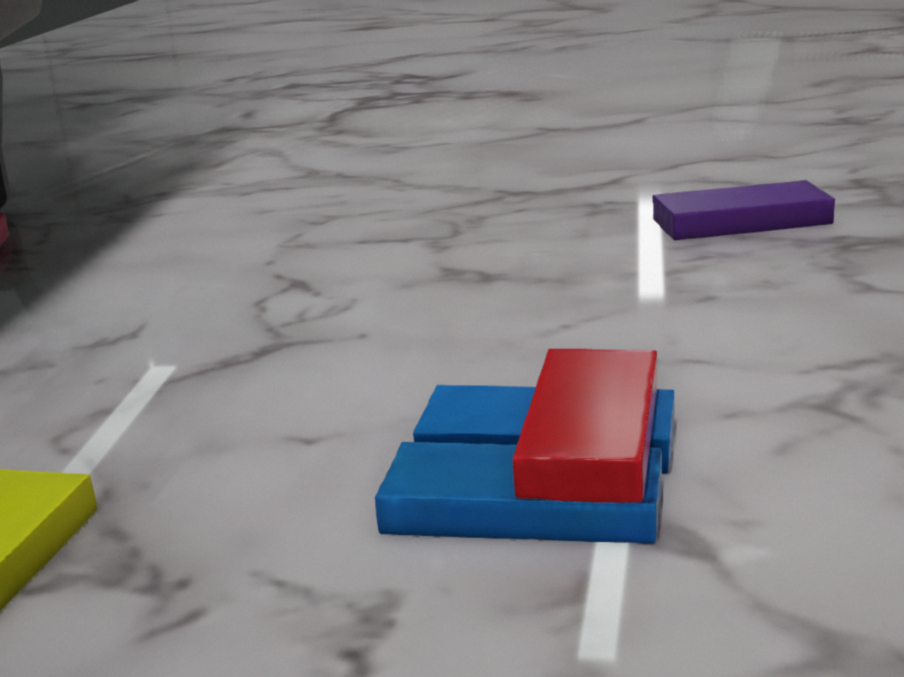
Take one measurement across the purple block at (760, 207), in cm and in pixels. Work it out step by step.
True size ≈ 4.6 cm
Edges: (652, 218), (834, 200)
Apparent size = √((834 − 652)² + (218 − 200)²) = 183 px
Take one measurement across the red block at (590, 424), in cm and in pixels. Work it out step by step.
True size ≈ 2.0 cm
Edges: (525, 420), (651, 428)
Apparent size = √((651 − 525)² + (428 − 420)²) = 126 px
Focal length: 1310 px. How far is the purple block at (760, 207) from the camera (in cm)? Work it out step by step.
Depth = focal length × true size ÷ apparent size = 1310 × 4.6 ÷ 183 = 32.9 cm
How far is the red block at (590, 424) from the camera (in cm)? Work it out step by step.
Depth = focal length × true size ÷ apparent size = 1310 × 2.0 ÷ 126 = 20.8 cm
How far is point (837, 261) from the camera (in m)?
0.312
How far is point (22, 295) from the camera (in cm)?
31.6
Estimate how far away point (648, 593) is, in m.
0.186
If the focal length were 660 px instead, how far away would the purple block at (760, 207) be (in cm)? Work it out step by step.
Depth = focal length × true size ÷ apparent size = 660 × 4.6 ÷ 183 = 16.6 cm
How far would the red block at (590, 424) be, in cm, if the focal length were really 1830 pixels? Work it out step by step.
Depth = focal length × true size ÷ apparent size = 1830 × 2.0 ÷ 126 = 29.0 cm
